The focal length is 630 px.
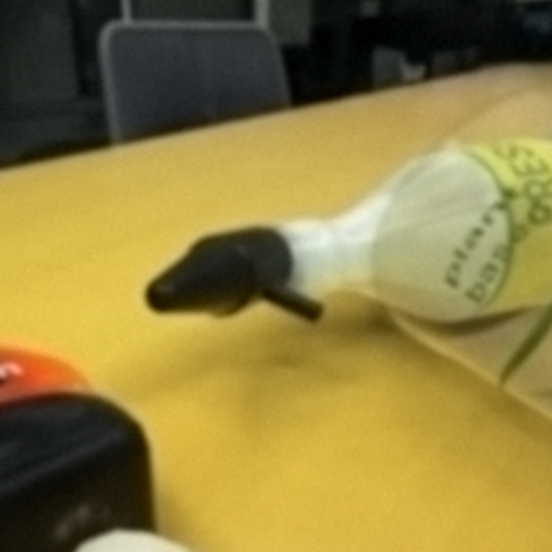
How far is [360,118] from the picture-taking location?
1002mm

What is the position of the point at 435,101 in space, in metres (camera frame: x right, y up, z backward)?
(0.253, 0.282, -1.196)

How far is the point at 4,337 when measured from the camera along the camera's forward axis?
24.9 cm

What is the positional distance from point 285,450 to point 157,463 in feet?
0.12

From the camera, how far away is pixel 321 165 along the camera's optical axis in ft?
2.07

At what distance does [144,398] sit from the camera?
20.5cm

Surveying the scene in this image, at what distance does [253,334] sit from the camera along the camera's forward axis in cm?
25.7

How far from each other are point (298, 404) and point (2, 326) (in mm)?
139

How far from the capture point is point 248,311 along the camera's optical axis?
280 mm

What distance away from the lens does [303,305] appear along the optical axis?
204 mm

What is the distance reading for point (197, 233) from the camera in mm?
405

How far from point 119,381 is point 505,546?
12.8cm

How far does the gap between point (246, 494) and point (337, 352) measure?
9.2cm

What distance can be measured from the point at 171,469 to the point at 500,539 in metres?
0.08

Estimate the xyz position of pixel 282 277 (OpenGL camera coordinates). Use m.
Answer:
(0.001, -0.001, -0.214)

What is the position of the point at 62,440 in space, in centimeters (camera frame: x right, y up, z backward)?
(-3.7, -2.8, -10.2)

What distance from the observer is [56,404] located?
0.372 feet

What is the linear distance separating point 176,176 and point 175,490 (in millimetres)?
465
